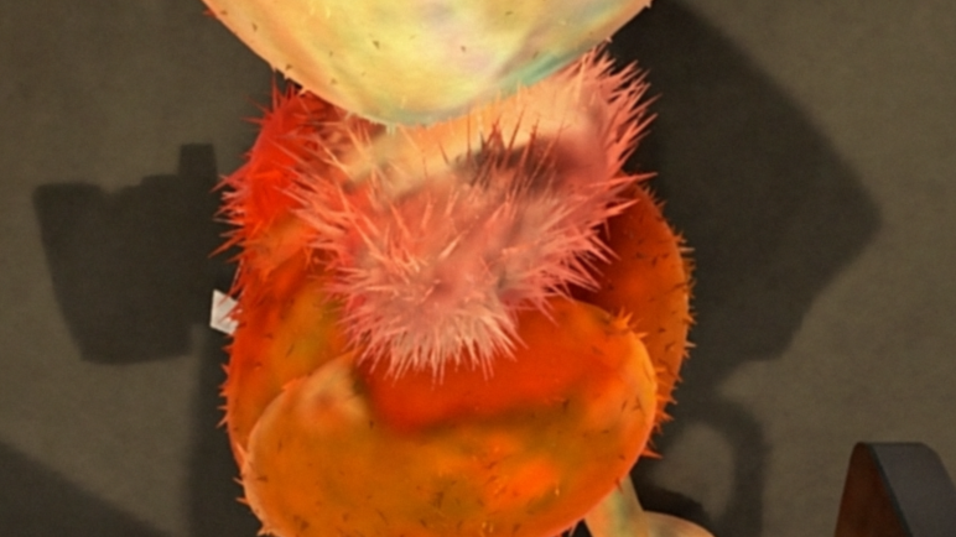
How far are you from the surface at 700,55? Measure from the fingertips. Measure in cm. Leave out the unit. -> 12.7
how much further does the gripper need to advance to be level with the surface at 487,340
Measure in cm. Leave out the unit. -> 3.2
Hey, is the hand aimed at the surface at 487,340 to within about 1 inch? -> Yes
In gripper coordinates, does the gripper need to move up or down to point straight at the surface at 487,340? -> down
